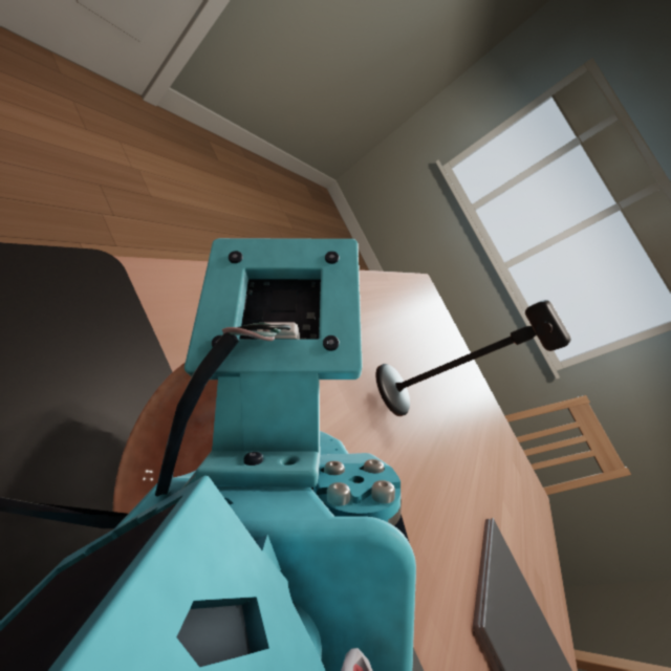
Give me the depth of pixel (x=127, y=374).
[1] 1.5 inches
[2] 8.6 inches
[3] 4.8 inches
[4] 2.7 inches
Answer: [2]
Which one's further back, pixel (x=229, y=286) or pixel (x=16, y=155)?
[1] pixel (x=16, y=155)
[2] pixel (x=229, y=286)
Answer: [1]
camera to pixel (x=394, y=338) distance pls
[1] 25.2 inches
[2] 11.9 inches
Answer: [1]
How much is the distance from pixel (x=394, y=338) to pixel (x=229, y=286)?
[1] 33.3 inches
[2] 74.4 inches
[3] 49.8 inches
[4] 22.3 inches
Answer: [4]
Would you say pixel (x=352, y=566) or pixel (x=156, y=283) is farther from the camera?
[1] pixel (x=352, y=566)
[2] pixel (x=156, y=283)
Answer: [2]
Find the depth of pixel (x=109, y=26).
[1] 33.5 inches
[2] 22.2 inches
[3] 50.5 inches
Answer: [3]
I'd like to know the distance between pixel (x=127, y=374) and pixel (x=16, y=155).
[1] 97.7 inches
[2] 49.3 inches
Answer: [2]
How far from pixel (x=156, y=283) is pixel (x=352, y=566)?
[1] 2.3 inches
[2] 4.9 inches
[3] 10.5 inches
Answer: [3]
